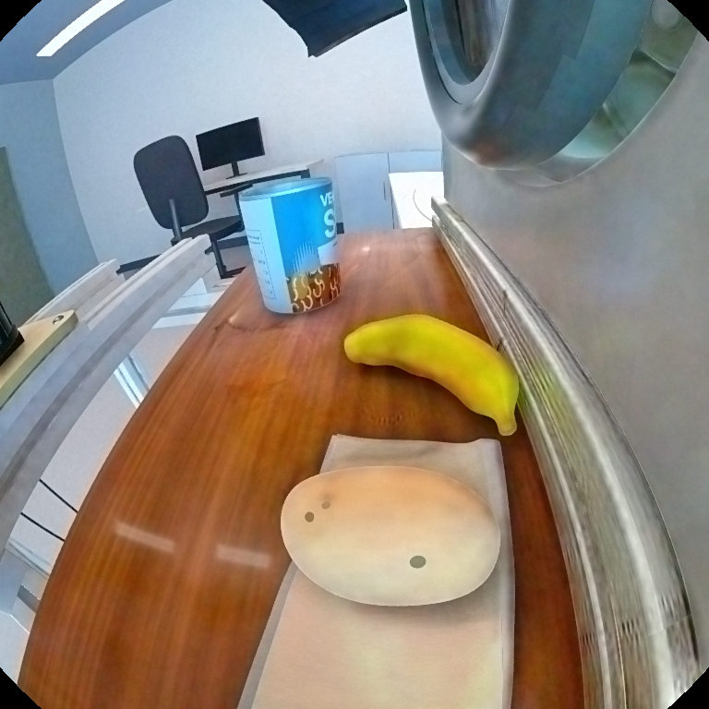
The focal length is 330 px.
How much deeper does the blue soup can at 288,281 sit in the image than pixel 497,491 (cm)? 10.8 centimeters
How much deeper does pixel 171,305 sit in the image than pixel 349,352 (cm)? 10.5 centimeters
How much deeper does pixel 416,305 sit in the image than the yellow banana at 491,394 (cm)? 9.6 centimeters
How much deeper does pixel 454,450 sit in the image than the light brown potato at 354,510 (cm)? 4.5 centimeters
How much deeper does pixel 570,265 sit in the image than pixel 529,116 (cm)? 2.4 centimeters
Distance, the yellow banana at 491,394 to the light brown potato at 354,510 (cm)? 7.5 centimeters
